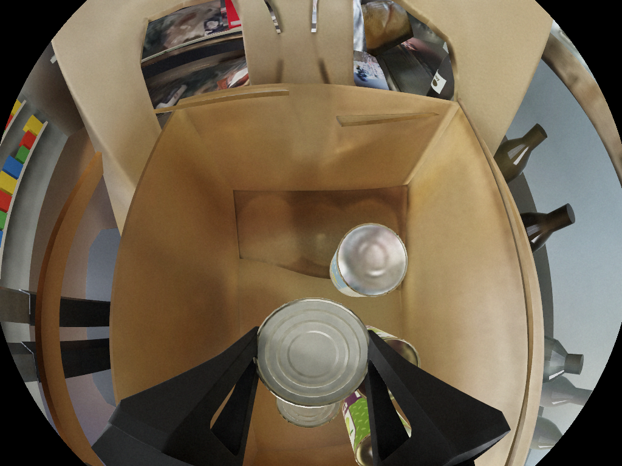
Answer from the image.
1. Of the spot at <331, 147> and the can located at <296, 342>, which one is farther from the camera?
The spot at <331, 147> sits farther back.
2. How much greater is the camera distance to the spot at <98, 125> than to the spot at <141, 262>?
The spot at <98, 125> sits 28 millimeters further back.
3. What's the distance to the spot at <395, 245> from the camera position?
I'd estimate 189 millimeters.
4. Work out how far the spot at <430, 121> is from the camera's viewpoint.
Estimated at 137 millimeters.
